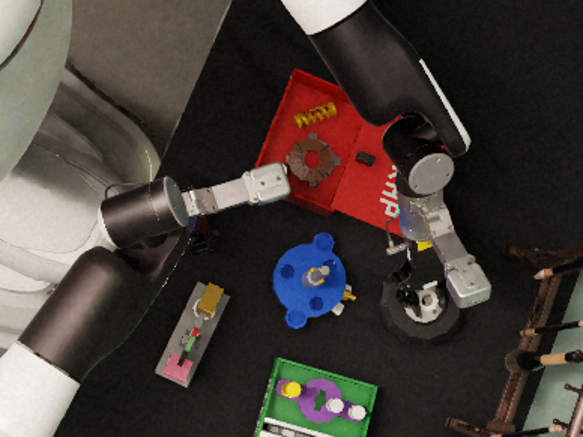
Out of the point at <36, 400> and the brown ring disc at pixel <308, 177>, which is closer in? point at <36, 400>
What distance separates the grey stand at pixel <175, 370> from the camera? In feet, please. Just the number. 4.7
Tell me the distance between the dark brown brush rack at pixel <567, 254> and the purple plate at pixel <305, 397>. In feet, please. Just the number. 1.3
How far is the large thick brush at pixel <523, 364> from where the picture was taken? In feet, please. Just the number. 4.7
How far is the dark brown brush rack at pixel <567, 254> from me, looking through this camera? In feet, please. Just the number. 4.9
